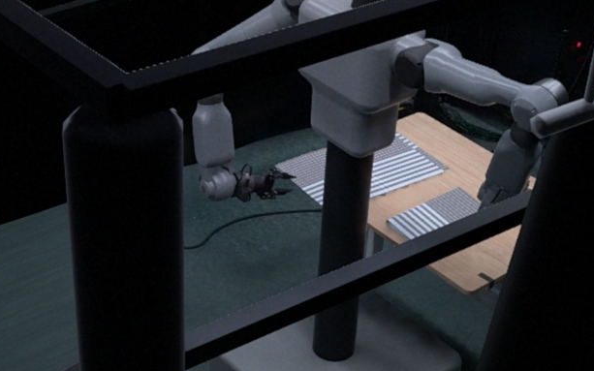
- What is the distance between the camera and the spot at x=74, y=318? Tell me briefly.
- That's 398 cm.
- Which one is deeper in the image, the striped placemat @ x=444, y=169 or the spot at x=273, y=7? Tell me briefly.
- The striped placemat @ x=444, y=169 is deeper.
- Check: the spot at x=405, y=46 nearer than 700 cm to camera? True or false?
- true
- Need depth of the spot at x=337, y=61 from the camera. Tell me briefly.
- Its depth is about 290 cm.
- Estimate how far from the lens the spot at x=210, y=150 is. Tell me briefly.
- I'd estimate 326 cm.
